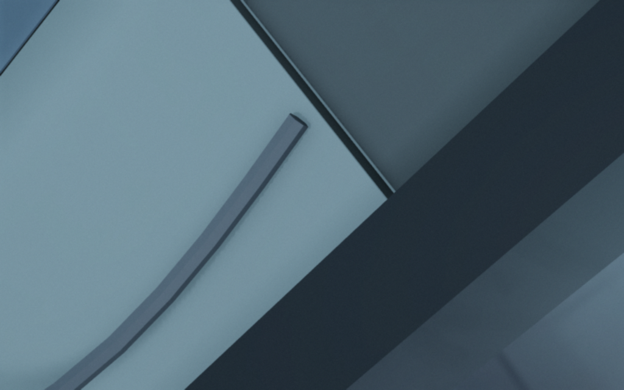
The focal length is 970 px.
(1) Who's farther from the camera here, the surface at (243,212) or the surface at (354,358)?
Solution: the surface at (243,212)
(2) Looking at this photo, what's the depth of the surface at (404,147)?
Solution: 309 mm
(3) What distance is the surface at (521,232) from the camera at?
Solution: 139 mm
